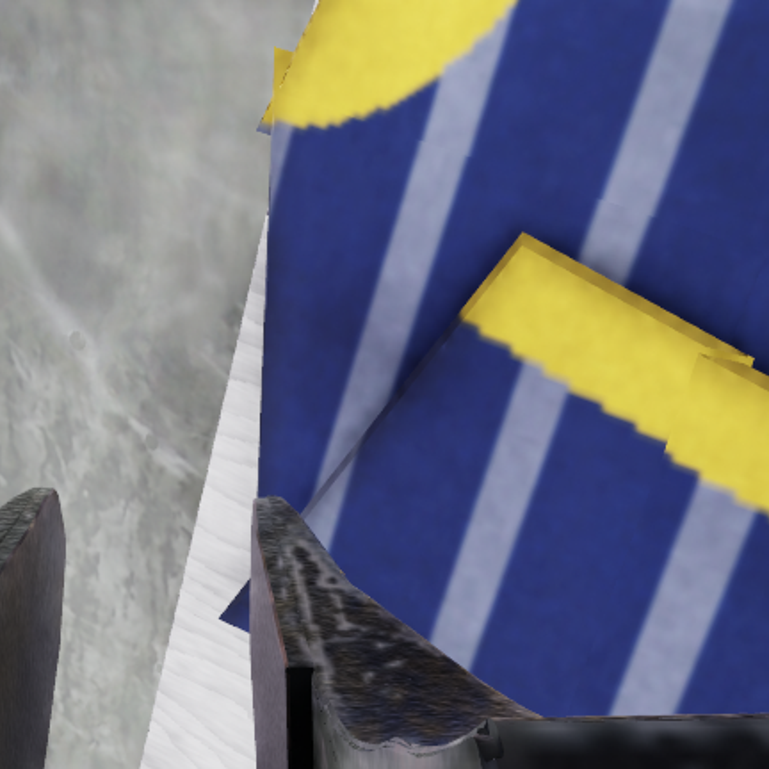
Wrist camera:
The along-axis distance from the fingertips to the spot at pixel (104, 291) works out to 14.0 cm.
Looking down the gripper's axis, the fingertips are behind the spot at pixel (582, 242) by 3.3 cm.
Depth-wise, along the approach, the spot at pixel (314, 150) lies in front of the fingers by 5.4 cm.
